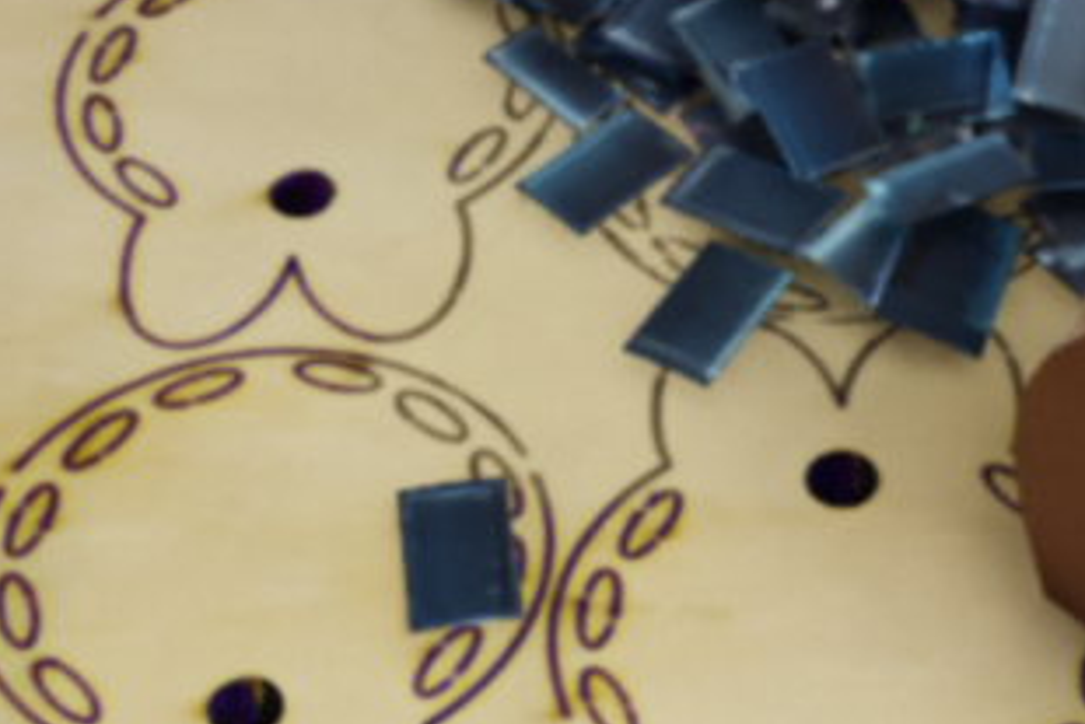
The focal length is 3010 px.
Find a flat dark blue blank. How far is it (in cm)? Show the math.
Pixel: (806, 124)
Endpoints: (770, 133), (853, 86)
Span in the image = √((853 - 770)² + (133 - 86)²) = 95 px
True span ≈ 1.5 cm
Distance = focal length · true span / span in the image = 3010 · 1.5 / 95 = 47.5 cm
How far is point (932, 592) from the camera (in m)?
0.42
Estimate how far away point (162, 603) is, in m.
0.42
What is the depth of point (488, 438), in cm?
44.0
